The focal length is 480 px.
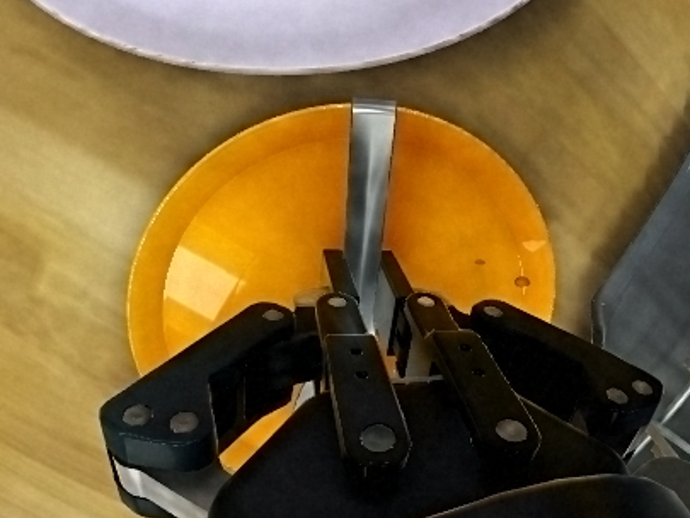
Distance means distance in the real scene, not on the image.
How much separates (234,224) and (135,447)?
0.10m

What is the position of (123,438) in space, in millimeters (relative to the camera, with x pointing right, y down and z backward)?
(-40, 33, -76)

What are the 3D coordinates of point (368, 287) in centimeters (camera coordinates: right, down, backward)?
(0.8, 1.0, -17.0)

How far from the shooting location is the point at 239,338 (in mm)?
109

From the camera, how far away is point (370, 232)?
6.24 inches

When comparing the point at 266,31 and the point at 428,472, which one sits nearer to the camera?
the point at 428,472

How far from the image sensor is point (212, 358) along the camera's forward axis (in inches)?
3.97

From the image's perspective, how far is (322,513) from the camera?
6.9cm

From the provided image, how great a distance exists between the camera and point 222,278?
0.18 metres

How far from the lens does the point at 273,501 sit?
70 millimetres

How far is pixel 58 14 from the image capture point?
116 millimetres

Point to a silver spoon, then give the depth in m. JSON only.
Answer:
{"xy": [368, 137], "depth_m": 0.141}

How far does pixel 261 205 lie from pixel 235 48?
56 mm

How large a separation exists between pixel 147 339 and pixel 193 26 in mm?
120

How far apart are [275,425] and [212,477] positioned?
132 mm

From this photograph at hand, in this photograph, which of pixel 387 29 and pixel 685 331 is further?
pixel 685 331

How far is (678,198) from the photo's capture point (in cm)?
17.6

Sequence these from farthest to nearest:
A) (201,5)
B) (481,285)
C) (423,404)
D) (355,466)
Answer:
(481,285) > (201,5) > (423,404) > (355,466)
